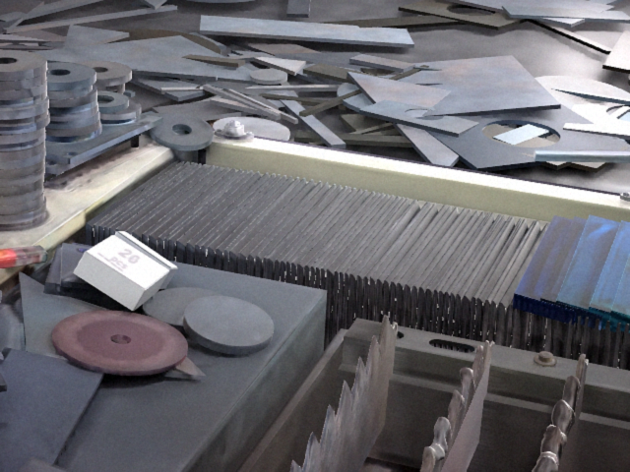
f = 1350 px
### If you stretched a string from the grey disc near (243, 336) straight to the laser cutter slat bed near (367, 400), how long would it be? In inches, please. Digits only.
4.4

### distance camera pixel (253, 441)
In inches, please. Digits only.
42.2

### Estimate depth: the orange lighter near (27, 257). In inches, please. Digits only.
45.9

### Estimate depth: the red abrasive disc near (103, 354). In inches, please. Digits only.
40.7

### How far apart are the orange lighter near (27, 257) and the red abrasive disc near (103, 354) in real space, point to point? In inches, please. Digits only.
6.9

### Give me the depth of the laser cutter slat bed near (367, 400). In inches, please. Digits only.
42.9

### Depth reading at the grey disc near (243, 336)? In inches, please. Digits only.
42.9

